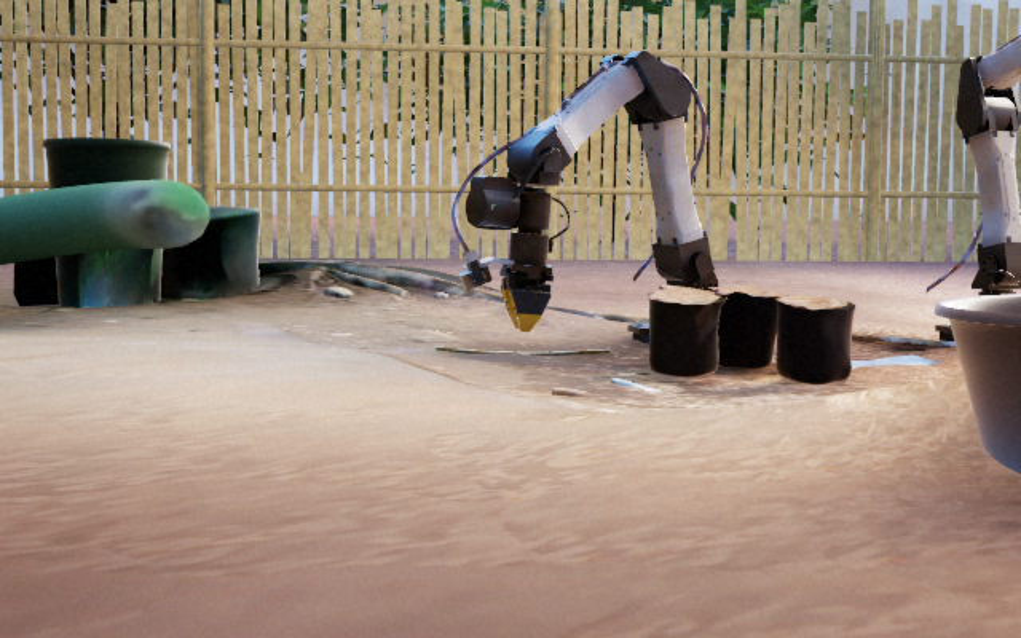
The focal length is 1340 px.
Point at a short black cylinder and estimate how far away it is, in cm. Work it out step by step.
Position in the image: (800, 334)
Edges: (810, 384), (816, 296)
Span in the image = √((816 - 810)² + (384 - 296)²) = 88 px
Real span ≈ 11.2 cm
Depth = focal length × real span / span in the image = 1340 × 11.2 / 88 = 170.5 cm
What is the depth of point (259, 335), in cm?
189.5
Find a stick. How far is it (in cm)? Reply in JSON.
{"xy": [369, 283], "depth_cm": 240.8}
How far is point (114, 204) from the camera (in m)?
2.034
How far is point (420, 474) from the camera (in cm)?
105.6
